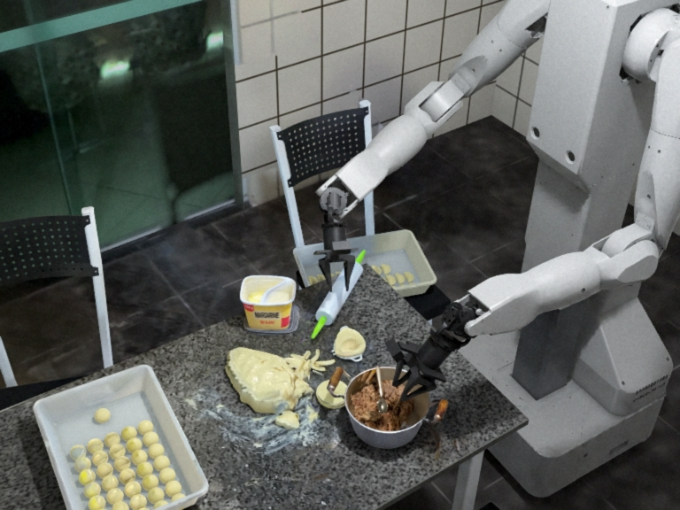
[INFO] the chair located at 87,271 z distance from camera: 2.42 metres
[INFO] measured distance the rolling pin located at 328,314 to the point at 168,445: 0.51 metres
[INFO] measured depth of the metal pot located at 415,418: 2.03 metres
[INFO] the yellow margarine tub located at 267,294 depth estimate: 2.27 metres
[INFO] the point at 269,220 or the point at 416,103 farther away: The point at 269,220
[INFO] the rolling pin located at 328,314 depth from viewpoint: 2.23 metres
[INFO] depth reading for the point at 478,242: 3.64 metres
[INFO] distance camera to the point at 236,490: 1.88 metres
